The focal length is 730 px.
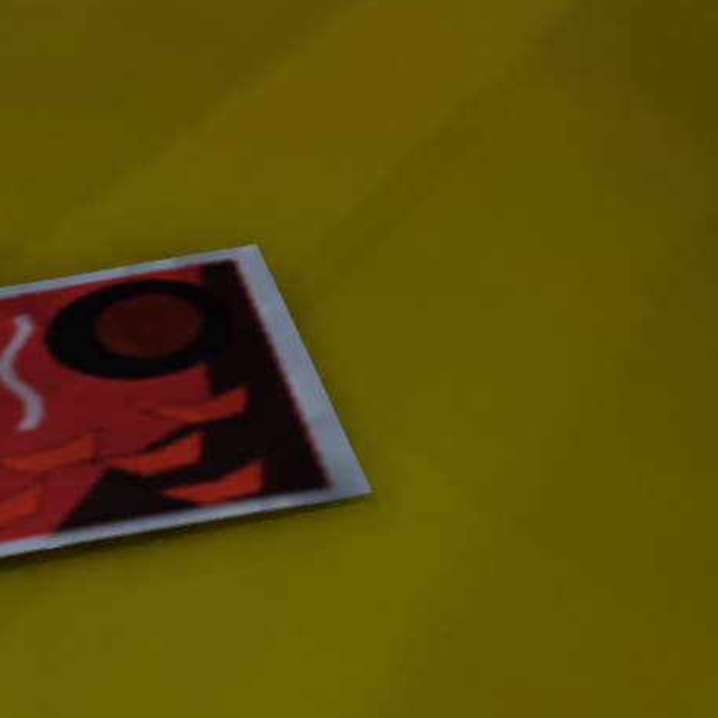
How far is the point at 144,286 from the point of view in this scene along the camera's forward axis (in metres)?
0.11

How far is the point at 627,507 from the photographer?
0.10 m

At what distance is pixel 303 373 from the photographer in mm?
103

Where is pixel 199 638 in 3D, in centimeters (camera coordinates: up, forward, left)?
(-3.3, 8.0, 1.9)

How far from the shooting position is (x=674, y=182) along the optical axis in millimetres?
146

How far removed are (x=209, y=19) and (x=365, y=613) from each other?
5.31 inches

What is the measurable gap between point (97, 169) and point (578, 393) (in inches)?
3.52

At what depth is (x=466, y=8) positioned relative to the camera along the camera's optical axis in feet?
0.58

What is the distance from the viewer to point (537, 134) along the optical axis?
0.15 meters

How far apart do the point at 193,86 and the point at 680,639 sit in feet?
0.42

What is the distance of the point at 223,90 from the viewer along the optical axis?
149 mm

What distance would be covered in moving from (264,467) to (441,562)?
25mm

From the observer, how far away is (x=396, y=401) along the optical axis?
0.348 ft

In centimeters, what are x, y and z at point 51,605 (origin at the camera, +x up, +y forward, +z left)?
(-3.0, 7.9, 3.7)

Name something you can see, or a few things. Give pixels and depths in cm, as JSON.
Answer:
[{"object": "red packet", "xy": [209, 370], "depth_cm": 9.9}]
